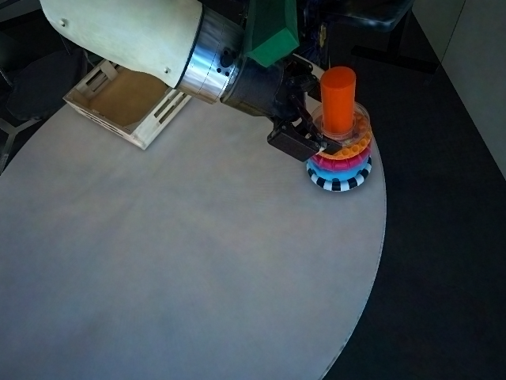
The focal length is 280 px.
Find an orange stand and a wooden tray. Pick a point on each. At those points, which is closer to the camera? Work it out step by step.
Orange stand: pixel (337, 89), depth: about 31.4 cm
Wooden tray: pixel (121, 106), depth: about 72.0 cm
Compare the depths: 31.4 < 72.0
Closer: orange stand
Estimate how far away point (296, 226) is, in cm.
45.4
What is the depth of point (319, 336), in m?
0.374
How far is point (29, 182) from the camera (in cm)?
67.7
